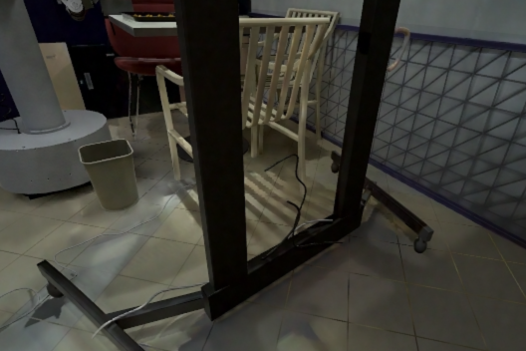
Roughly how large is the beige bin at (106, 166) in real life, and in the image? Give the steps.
Physical size ≈ 32.1 cm
Edge pixels: (103, 141), (116, 211)
Apparent size = √((116 - 103)² + (211 - 141)²) = 71 px
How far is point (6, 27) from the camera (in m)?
1.17
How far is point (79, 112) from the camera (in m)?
1.63
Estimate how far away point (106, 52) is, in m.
2.14
